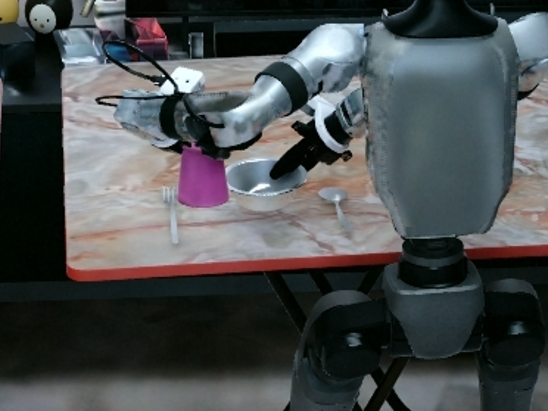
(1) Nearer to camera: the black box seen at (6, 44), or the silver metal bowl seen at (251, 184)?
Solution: the silver metal bowl
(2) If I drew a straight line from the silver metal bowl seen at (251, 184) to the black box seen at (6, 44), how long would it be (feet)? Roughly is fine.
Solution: approx. 4 feet
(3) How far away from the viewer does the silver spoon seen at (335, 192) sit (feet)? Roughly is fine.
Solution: approx. 15 feet
